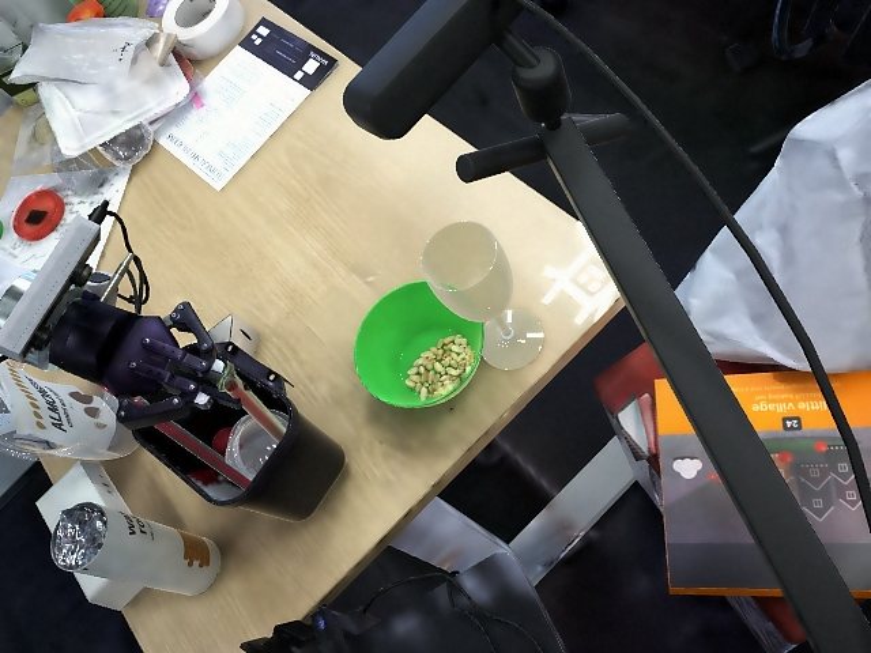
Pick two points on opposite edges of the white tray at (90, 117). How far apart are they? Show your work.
Real size ≈ 23.4 cm
Edges: (49, 123), (179, 68)
Size in pixels = √((179 - 49)² + (123 - 68)²) = 141 px
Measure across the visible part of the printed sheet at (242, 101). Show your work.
Real size ≈ 27.7 cm
Edges: (185, 163), (302, 39)
Size in pixels = √((302 - 185)² + (163 - 39)²) = 170 px
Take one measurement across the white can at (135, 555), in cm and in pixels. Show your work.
Real size ≈ 6.8 cm
Edges: (129, 583), (143, 518)
Size in pixels = √((143 - 129)² + (583 - 518)²) = 66 px
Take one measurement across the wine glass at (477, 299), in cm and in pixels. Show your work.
Real size ≈ 6.7 cm
Edges: (456, 314), (513, 276)
Size in pixels = √((513 - 456)² + (314 - 276)²) = 69 px
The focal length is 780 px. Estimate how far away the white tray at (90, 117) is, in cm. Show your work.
Distance from the camera = focal length · real size / size in pixels = 780 · 23.4 / 141 = 129.4 cm
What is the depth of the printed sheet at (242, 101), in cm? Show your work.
Distance from the camera = focal length · real size / size in pixels = 780 · 27.7 / 170 = 127.1 cm
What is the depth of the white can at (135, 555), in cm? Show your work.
Distance from the camera = focal length · real size / size in pixels = 780 · 6.8 / 66 = 80.4 cm
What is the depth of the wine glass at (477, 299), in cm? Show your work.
Distance from the camera = focal length · real size / size in pixels = 780 · 6.7 / 69 = 75.7 cm
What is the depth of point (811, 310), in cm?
85.3
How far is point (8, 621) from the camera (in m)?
1.91
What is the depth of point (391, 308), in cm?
94.2
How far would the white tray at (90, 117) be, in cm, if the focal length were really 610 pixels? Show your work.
Distance from the camera = focal length · real size / size in pixels = 610 · 23.4 / 141 = 101.2 cm
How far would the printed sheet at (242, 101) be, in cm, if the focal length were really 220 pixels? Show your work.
Distance from the camera = focal length · real size / size in pixels = 220 · 27.7 / 170 = 35.8 cm
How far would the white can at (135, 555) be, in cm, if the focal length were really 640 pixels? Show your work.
Distance from the camera = focal length · real size / size in pixels = 640 · 6.8 / 66 = 65.9 cm
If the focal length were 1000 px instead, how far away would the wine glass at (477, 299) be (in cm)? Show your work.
Distance from the camera = focal length · real size / size in pixels = 1000 · 6.7 / 69 = 97.1 cm
